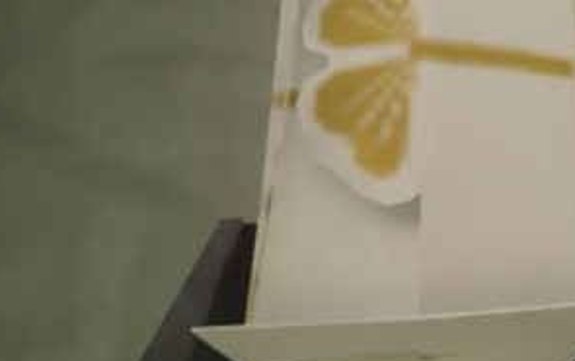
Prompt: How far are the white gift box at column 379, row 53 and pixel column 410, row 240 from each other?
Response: About 3.0 cm

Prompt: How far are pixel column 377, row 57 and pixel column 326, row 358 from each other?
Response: About 4.6 cm

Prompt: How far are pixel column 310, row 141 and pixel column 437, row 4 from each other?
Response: About 3.0 cm

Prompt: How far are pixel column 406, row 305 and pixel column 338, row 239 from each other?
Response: About 1.5 cm

